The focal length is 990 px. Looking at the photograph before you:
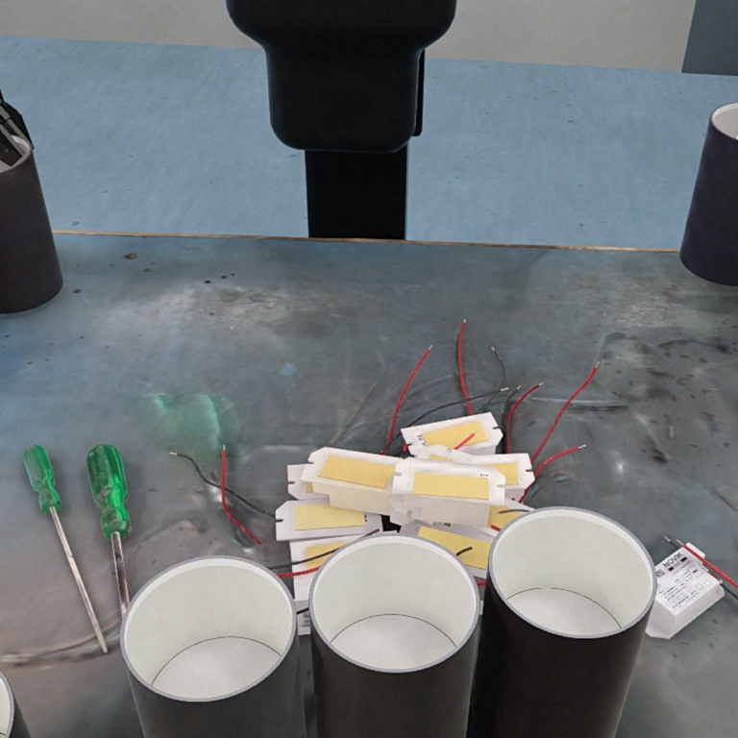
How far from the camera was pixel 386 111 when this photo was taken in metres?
1.18

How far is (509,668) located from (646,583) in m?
0.10

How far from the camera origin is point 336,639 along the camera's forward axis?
67.6 centimetres

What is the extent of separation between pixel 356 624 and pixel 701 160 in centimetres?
64.0

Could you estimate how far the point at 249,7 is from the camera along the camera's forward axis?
3.532 ft

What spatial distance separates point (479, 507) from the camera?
2.551 ft

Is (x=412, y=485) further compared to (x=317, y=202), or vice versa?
(x=317, y=202)

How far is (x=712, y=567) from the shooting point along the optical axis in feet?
2.60

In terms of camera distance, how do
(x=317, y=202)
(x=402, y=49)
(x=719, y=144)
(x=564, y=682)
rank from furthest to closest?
(x=317, y=202) > (x=402, y=49) > (x=719, y=144) > (x=564, y=682)

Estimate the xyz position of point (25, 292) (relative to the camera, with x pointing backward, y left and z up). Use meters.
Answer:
(-1.086, 0.377, 0.084)

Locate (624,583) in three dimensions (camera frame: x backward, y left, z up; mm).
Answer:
(-664, -171, -144)

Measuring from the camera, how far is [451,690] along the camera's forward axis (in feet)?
1.95

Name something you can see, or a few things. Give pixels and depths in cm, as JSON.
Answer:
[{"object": "lamp housing", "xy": [580, 661], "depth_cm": 59.4}, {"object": "green screwdriver", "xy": [44, 476], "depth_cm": 88.8}, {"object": "taped driver", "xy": [517, 481], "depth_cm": 86.7}]

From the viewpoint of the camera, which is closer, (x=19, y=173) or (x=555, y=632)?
(x=555, y=632)

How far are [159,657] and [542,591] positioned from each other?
270 mm

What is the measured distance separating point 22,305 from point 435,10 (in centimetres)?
55.5

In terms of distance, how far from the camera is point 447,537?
2.565 ft

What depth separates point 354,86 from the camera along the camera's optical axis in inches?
45.47
